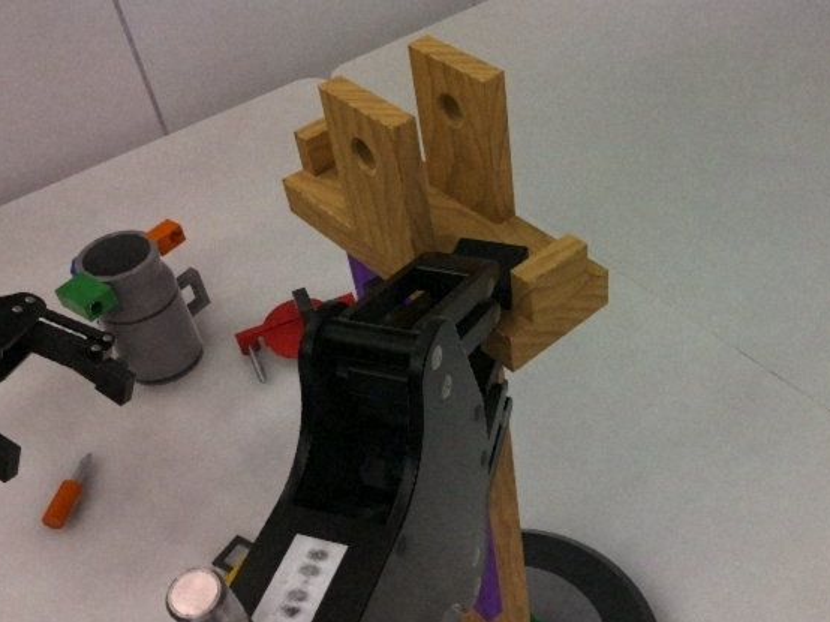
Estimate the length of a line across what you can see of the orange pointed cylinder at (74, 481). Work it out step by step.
Real size ≈ 5.4 cm
Endpoints: (49, 527), (91, 452)
Size in pixels = √((91 - 49)² + (527 - 452)²) = 86 px
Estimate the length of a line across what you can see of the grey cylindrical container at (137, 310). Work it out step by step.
Real size ≈ 11.0 cm
Endpoints: (107, 233), (166, 383)
Size in pixels = √((166 - 107)² + (383 - 233)²) = 161 px
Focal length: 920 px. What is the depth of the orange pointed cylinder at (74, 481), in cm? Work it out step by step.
Depth = focal length × real size / size in pixels = 920 × 5.4 / 86 = 57.8 cm
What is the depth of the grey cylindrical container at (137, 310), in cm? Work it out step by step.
Depth = focal length × real size / size in pixels = 920 × 11.0 / 161 = 62.9 cm
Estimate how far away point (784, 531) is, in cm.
54.6
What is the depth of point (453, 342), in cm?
17.9
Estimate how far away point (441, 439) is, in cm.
18.1
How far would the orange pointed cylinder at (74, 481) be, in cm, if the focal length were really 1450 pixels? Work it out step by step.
Depth = focal length × real size / size in pixels = 1450 × 5.4 / 86 = 91.0 cm
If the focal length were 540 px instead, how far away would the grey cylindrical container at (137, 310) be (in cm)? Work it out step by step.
Depth = focal length × real size / size in pixels = 540 × 11.0 / 161 = 36.9 cm
